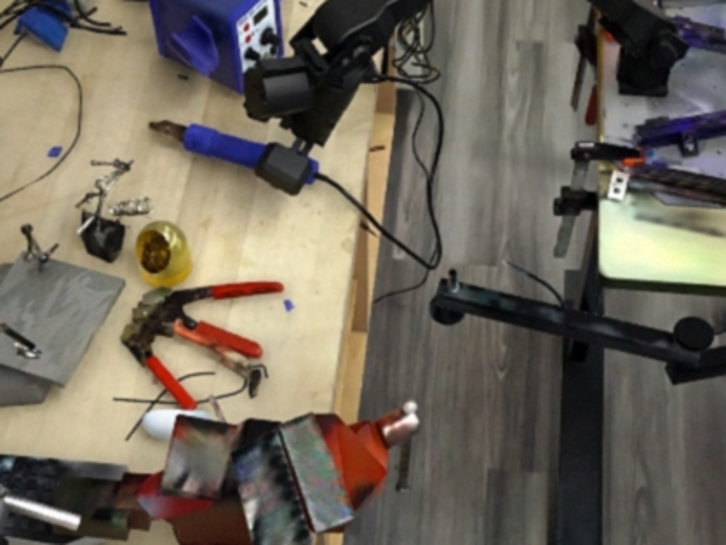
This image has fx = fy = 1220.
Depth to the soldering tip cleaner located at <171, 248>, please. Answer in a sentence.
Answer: The distance from the camera to the soldering tip cleaner located at <171, 248> is 1.44 meters.
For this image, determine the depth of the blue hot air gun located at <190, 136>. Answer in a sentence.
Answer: The blue hot air gun located at <190, 136> sits 1.59 meters from the camera.
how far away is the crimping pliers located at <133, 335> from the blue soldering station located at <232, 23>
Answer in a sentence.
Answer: Measured point to point, the blue soldering station located at <232, 23> and the crimping pliers located at <133, 335> are 0.43 meters apart.
